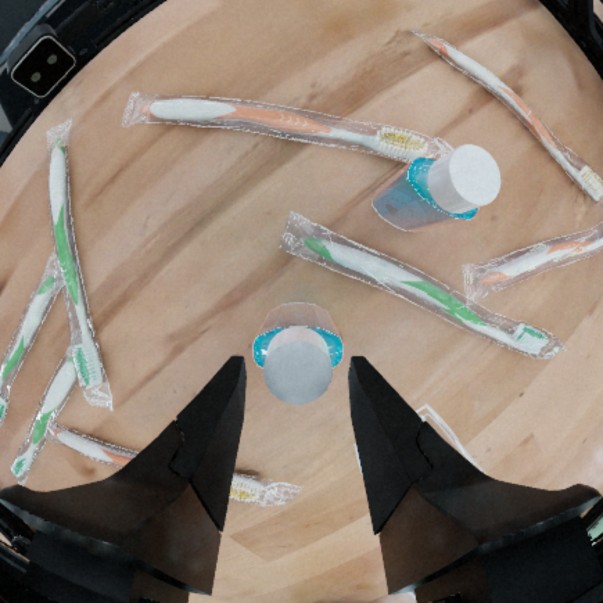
* **deeper object, the small white capped bottle at (417, 214) vs the green toothbrush at (38, 438):** the green toothbrush
* **depth to the orange toothbrush at (115, 455):** 18.6 centimeters
* **camera range to the point at (147, 280):** 18.2 centimeters
